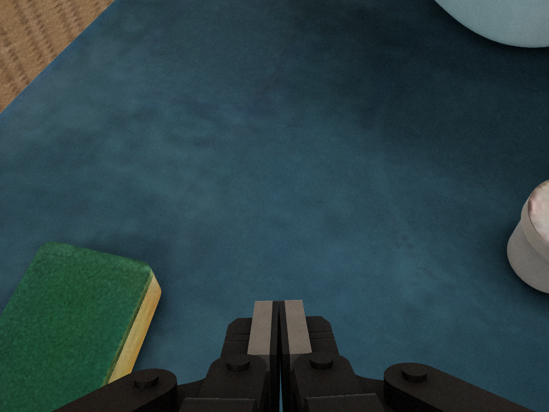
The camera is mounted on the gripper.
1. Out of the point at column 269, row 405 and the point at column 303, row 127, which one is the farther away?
The point at column 303, row 127
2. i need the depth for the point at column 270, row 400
About 12.2 cm
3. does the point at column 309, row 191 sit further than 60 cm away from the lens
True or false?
False
